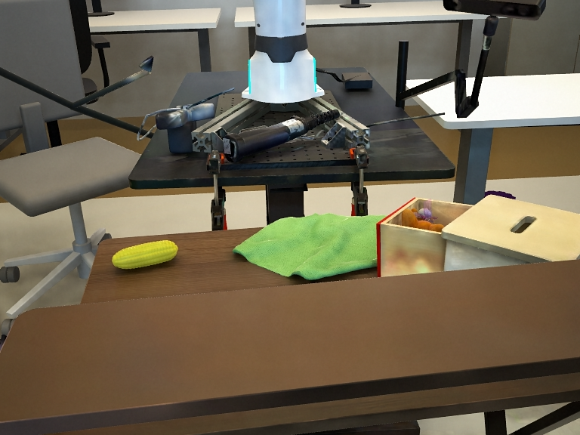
The camera depth at the surface at (x=345, y=331) is twenty inches.
The yellow corn at (x=130, y=257) lies at roughly thirty-four inches from the camera.
The green cloth at (x=285, y=240) and the yellow corn at (x=130, y=257) are nine inches apart.
The camera depth at the green cloth at (x=285, y=240) is thirty-seven inches.
